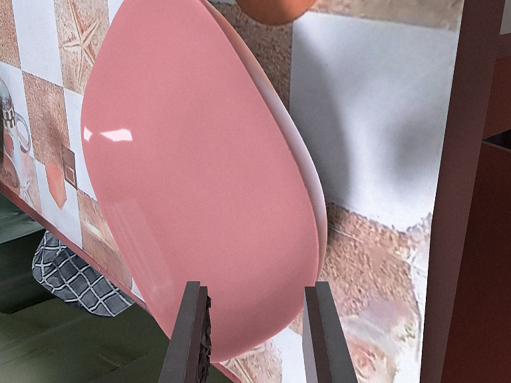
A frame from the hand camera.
Measured against the claw, point 68,173 lies left.
Aligning the claw with point 5,10 in the gripper's frame takes 17.5cm left and 5.0cm up.
The side offset from the fingertips to point 360,10 works out to 3.3cm right.
Point 5,10 lies ahead of the gripper tips, along the gripper axis, by 29.9cm.
The forward offset of point 68,173 from the gripper's fingertips along the tool axis is 24.4cm.
